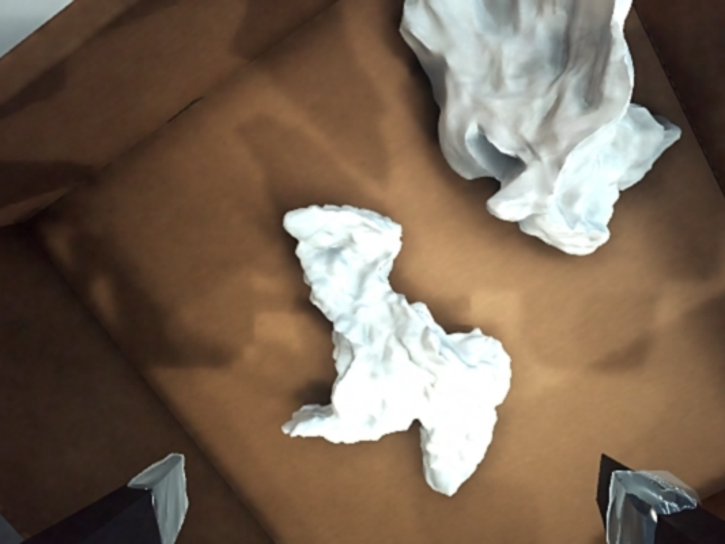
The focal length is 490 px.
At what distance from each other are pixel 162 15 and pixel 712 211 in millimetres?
149

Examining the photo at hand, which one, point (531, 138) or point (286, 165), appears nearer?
point (531, 138)

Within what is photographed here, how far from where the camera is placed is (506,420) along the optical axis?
0.516 ft

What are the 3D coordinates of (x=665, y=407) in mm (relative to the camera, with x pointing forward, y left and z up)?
(153, -97, -43)

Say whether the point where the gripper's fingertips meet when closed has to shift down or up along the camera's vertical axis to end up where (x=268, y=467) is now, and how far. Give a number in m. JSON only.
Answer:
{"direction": "down", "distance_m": 0.023}

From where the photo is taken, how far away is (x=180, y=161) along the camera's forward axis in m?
0.145

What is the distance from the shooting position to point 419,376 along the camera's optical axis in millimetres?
138

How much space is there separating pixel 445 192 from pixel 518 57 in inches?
1.66

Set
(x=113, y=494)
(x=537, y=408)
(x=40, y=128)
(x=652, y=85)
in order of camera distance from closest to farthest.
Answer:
1. (x=113, y=494)
2. (x=40, y=128)
3. (x=652, y=85)
4. (x=537, y=408)

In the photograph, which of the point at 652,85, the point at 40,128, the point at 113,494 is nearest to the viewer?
the point at 113,494

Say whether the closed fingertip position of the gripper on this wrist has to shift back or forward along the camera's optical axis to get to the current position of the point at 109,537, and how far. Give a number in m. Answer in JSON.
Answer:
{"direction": "back", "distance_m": 0.021}

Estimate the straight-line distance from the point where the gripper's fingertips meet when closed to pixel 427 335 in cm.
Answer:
4.4

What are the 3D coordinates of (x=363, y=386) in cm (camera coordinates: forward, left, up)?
(14.1, -0.1, -3.3)

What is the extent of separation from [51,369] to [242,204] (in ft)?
0.217

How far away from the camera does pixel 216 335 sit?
0.157 m

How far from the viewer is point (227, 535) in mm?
155

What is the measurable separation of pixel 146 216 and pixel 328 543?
0.125 m

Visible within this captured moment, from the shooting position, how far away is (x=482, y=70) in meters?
0.118

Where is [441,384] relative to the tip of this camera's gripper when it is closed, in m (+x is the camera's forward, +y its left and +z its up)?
(0.042, -0.017, 0.011)

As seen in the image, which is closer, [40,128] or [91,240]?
[40,128]

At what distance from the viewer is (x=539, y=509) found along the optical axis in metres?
0.164

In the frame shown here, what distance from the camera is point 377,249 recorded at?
0.457ft

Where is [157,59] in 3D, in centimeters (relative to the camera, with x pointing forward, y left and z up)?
(10.4, 4.2, 4.4)

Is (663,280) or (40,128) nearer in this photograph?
(40,128)

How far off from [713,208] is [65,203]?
19.0 cm

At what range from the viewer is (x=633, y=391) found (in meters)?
0.152
